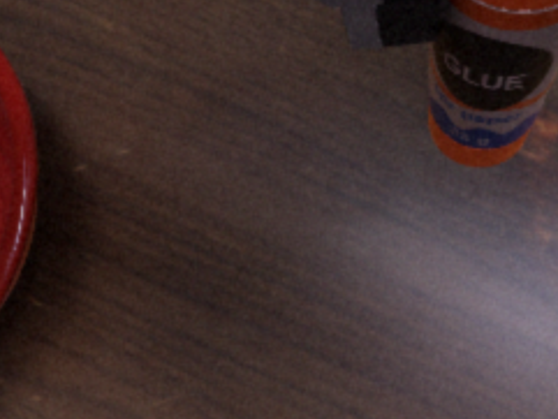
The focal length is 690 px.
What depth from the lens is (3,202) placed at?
0.289 m

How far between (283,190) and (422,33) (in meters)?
0.165

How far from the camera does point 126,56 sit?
293mm

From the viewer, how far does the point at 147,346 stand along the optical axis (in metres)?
0.266

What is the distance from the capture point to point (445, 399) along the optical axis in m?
0.239

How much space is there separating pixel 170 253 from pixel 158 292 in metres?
0.015

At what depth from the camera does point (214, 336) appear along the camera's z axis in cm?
26.1

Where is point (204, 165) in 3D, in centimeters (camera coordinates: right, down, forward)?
(-2.8, -1.8, 27.6)

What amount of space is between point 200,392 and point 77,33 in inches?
6.17

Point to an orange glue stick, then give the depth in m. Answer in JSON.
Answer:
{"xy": [485, 89], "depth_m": 0.118}

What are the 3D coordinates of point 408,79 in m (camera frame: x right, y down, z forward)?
(0.052, -0.051, 0.265)

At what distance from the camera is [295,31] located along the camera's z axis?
279mm

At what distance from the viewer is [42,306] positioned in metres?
0.278

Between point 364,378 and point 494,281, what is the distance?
58 millimetres

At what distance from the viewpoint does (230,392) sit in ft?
0.839
